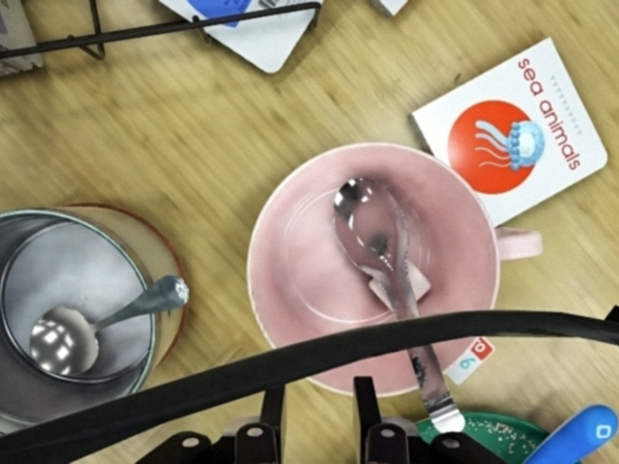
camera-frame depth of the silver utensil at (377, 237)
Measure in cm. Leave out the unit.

32.5

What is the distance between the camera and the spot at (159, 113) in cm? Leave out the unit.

33.4

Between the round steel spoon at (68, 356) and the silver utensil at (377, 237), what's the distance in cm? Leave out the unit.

19.9

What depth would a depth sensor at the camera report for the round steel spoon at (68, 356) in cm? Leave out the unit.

31.4

